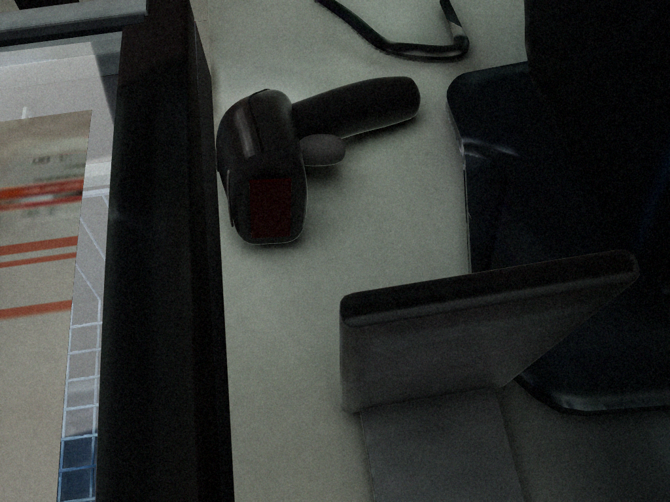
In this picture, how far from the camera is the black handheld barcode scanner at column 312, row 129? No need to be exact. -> ~40 centimetres
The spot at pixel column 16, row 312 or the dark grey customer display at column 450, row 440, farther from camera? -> the spot at pixel column 16, row 312
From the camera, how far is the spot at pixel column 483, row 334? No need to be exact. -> ~22 centimetres
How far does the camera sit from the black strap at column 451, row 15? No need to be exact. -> ~48 centimetres
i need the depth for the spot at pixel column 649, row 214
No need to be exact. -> ~32 centimetres
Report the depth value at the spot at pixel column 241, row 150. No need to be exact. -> ~35 centimetres
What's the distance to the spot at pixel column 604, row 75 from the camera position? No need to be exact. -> ~33 centimetres
